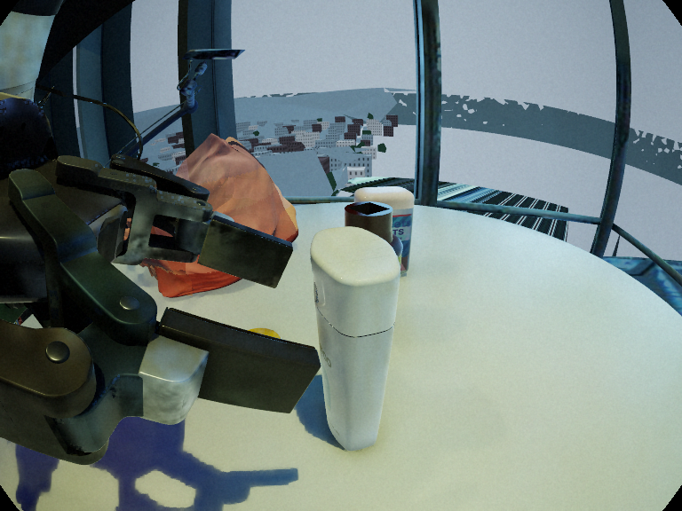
Give an estimate of the distance between the point at (435,256) and the white bottle at (353,426). Use inches. Just the number.
10.7

Checking: how far is the white bottle at (353,426) from my camera right now? Use inches. Just the number.
4.7

distance camera the point at (366,220)
Use inches. Just the number.
7.0

